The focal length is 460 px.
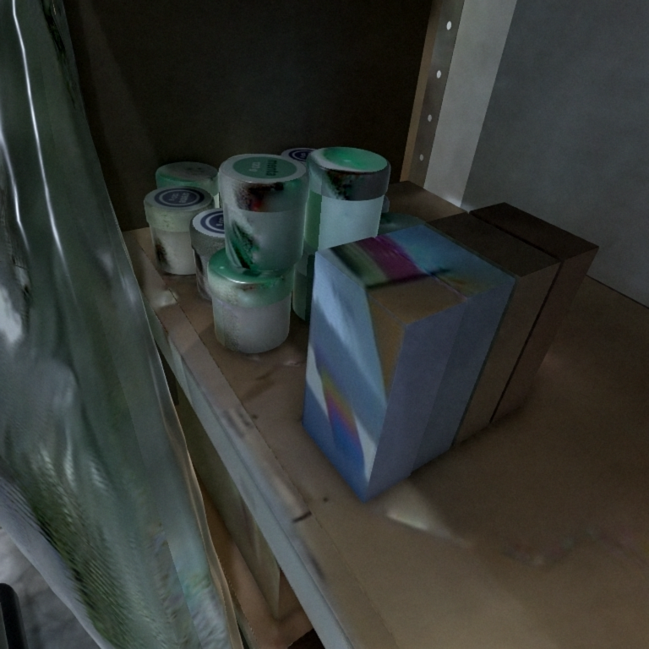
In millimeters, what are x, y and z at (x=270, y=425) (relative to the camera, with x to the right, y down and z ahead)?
(-33, 61, 282)

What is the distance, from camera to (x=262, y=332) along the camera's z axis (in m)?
0.318

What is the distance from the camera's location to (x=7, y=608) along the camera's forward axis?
695mm

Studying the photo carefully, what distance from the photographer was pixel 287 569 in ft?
0.783

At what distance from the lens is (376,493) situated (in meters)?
0.246

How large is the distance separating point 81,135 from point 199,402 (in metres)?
0.199

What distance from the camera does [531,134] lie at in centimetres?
50.8

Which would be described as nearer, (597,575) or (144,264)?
(597,575)

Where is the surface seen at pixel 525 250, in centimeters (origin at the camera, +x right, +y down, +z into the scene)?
(9.8, -3.6, 22.7)

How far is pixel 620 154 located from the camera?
440 millimetres

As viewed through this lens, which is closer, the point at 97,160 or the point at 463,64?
the point at 97,160

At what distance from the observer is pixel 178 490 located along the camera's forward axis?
1.021 feet

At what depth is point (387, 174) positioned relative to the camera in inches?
11.96

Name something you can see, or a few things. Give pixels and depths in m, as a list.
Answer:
- jar (252, 180): 0.267 m
- blue carton (390, 338): 0.181 m

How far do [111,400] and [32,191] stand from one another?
0.141 metres

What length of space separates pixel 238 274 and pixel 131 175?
21.5 cm

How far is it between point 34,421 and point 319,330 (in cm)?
20.5

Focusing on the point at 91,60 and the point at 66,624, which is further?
the point at 66,624
